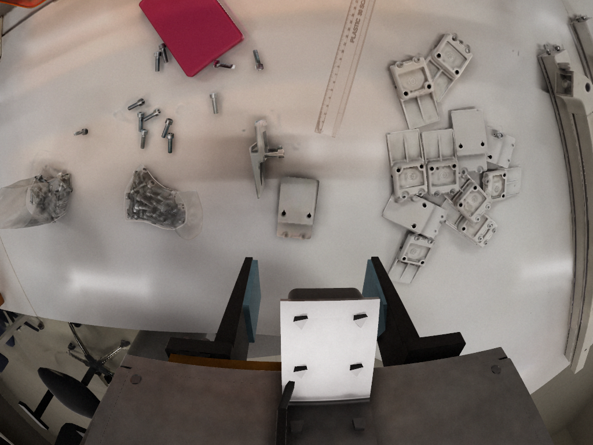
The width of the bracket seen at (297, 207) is 46 millimetres.
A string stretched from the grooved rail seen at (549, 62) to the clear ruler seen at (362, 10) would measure 291 millimetres.
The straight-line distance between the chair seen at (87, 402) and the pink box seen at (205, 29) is 1829 millimetres.
